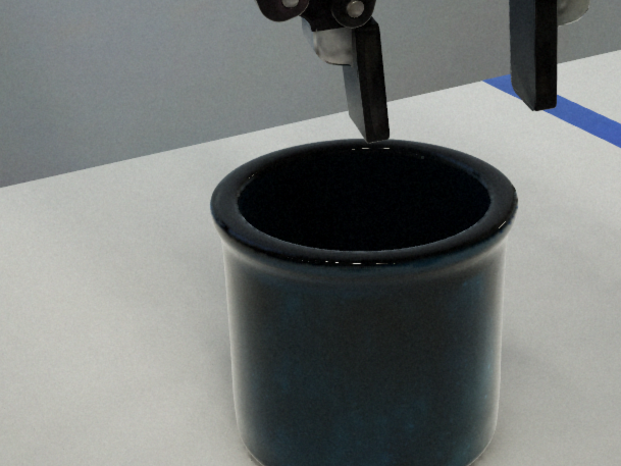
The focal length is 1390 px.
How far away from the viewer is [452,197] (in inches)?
19.61

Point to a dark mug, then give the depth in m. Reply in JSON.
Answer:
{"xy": [355, 231], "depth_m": 0.521}

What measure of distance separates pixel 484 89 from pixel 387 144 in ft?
1.101

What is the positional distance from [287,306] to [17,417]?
136mm

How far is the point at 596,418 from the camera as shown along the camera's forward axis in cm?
50.7

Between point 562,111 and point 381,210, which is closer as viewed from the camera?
point 381,210

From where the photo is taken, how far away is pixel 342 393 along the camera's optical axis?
44.8 centimetres

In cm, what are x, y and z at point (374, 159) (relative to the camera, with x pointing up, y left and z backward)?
(2.7, -2.4, -50.9)

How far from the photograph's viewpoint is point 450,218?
50.2cm

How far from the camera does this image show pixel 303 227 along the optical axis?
51.4 centimetres

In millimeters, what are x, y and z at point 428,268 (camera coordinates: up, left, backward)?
(-11, -36, -427)

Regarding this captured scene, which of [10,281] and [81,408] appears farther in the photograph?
[10,281]

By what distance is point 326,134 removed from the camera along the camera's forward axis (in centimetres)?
77.1

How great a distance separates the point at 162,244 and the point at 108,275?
0.123 ft

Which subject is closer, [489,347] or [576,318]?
[489,347]

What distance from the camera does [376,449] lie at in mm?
456

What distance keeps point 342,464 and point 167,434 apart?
77 mm

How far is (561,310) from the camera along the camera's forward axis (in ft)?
1.906
